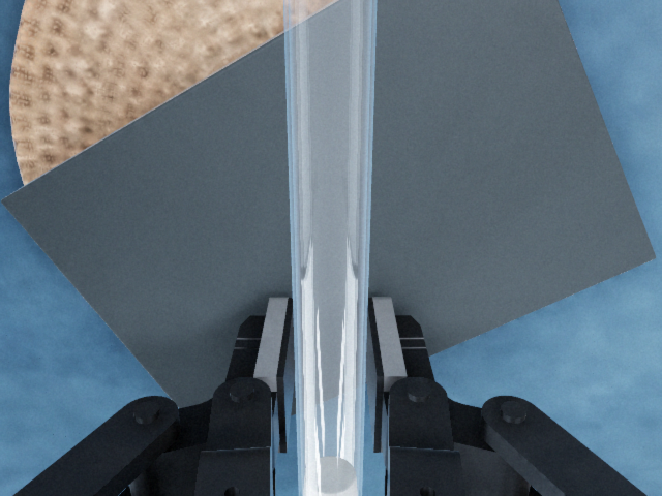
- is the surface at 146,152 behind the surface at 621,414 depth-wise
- no
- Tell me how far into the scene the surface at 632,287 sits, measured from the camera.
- approx. 203 millimeters
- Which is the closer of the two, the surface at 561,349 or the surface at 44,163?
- the surface at 44,163
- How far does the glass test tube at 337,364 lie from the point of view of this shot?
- approx. 159 millimeters
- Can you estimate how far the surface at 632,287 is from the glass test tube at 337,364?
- approx. 108 millimeters
